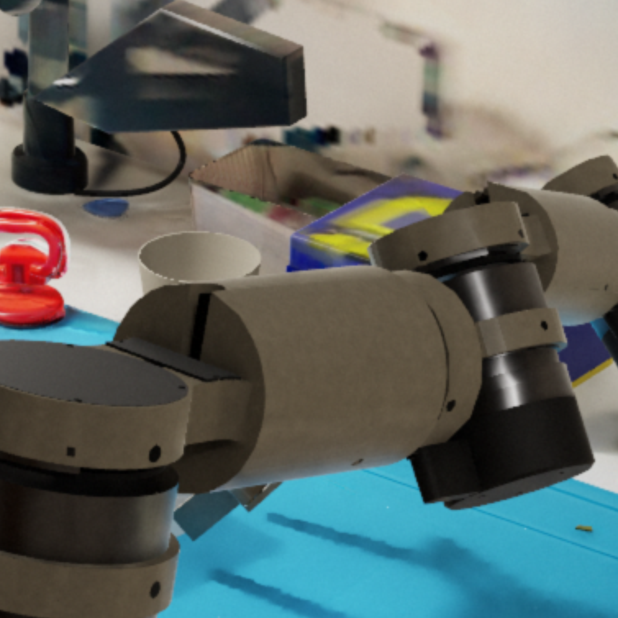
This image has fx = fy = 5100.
<question>I want the depth gap: how far behind point (45, 615) is the red suction cup located at (13, 269)?</question>
<answer>0.94 m</answer>
<question>What distance is there between the red suction cup located at (13, 269) and point (197, 345)?</question>
<answer>0.83 m</answer>
<question>Which sits further from the lens, point (23, 222) or point (197, 345)?</question>
<answer>Point (23, 222)</answer>
<question>What depth does the camera see point (327, 438) at?</question>
<answer>2.36 m</answer>
<question>Let me know the depth of point (515, 222).</question>
<answer>2.51 m</answer>
